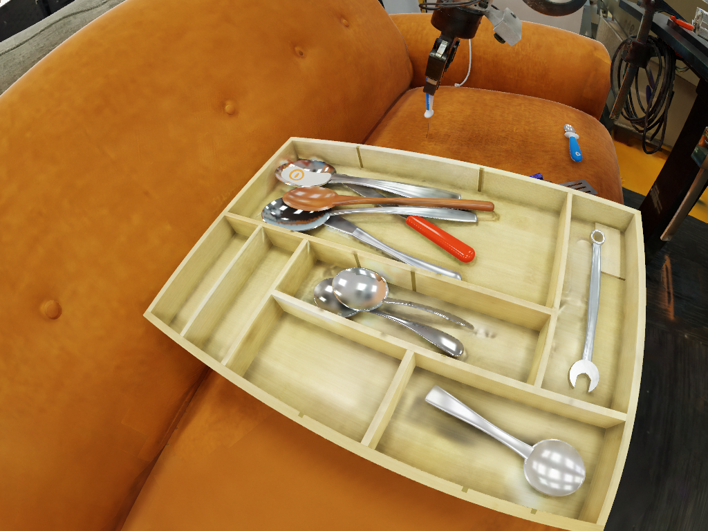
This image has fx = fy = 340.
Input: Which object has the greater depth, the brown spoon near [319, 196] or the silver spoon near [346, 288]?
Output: the brown spoon
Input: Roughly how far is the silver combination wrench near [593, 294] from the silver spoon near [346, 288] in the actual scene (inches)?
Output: 9.1 inches
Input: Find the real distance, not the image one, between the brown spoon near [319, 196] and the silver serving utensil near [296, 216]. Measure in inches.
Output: 1.4 inches
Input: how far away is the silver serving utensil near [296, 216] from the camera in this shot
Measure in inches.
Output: 15.0 inches
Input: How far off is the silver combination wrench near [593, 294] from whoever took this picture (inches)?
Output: 9.8 inches
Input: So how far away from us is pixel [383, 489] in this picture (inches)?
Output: 11.9 inches
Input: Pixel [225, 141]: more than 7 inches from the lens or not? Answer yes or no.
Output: yes
